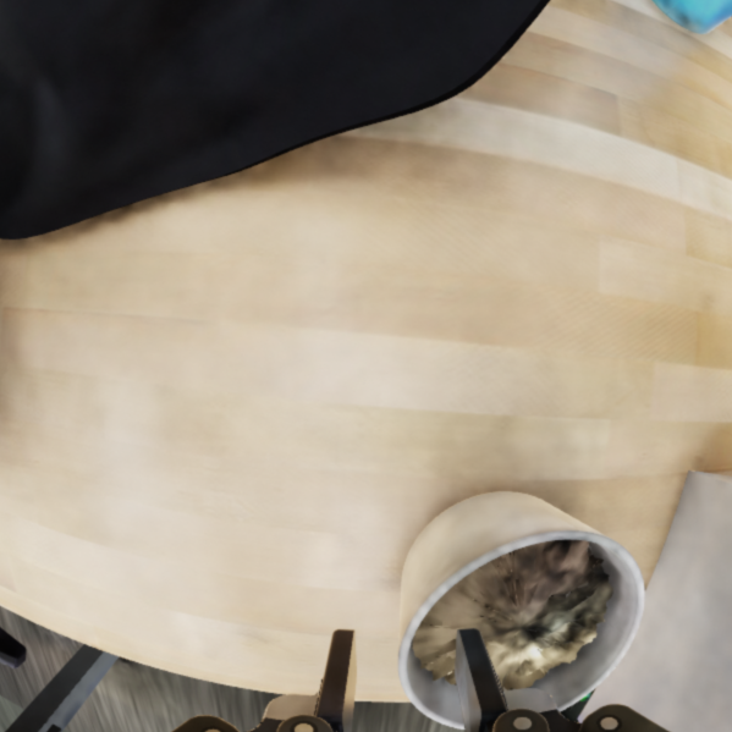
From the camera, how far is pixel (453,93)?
7.6 cm
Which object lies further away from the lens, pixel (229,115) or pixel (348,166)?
pixel (348,166)
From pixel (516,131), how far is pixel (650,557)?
21.1 cm
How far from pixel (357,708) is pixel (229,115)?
172.5 cm
